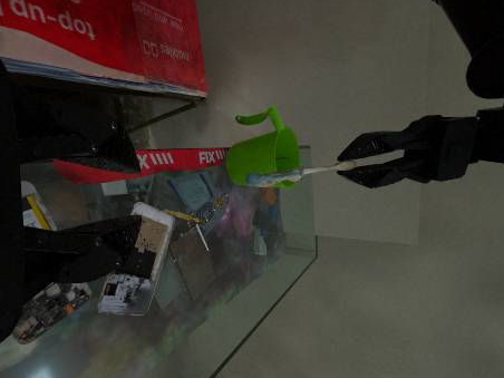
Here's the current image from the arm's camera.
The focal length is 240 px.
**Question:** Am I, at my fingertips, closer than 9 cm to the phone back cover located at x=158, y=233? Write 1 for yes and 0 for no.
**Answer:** 0

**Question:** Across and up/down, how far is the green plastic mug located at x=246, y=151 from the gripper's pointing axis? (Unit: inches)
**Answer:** The gripper should go 3.5 in to the right and 3.3 in up.

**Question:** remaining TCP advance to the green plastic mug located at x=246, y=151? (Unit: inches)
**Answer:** The green plastic mug located at x=246, y=151: 11.0 in.

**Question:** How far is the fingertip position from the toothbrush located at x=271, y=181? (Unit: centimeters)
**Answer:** Estimated at 17.8 cm.

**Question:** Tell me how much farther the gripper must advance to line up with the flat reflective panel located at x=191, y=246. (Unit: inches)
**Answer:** 9.0 in from the fingertips.

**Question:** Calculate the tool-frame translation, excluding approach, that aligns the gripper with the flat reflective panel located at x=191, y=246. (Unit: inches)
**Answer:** To line the gripper up with the flat reflective panel located at x=191, y=246 in its own frame, it should move 0.4 in to the left and 3.7 in down.

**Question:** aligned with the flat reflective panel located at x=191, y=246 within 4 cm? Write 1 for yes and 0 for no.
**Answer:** 0

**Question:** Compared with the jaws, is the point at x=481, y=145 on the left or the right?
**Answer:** Right for the point at x=481, y=145.

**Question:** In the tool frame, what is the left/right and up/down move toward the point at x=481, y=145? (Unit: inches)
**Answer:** The sideways and vertical offset from the gripper's axis to the point at x=481, y=145 is 15.7 in to the right and 2.6 in up.

